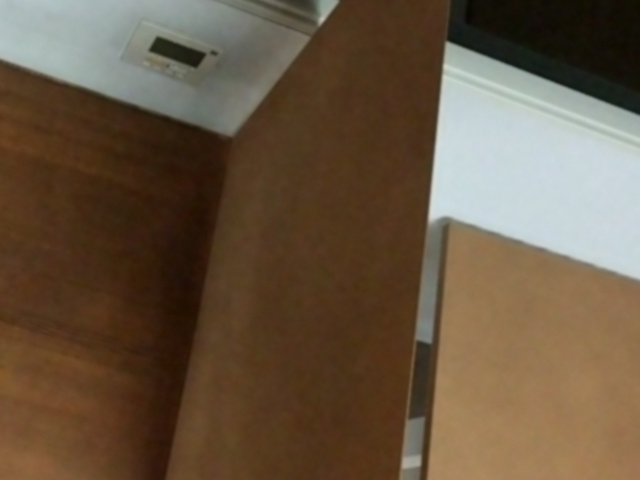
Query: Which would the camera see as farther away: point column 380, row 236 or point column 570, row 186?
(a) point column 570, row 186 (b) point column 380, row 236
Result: (a)
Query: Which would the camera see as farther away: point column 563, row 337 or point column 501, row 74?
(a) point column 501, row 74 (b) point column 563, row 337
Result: (b)
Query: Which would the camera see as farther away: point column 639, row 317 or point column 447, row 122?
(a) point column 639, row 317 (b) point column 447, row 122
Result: (a)
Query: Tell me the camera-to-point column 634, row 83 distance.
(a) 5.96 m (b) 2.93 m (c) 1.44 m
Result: (c)
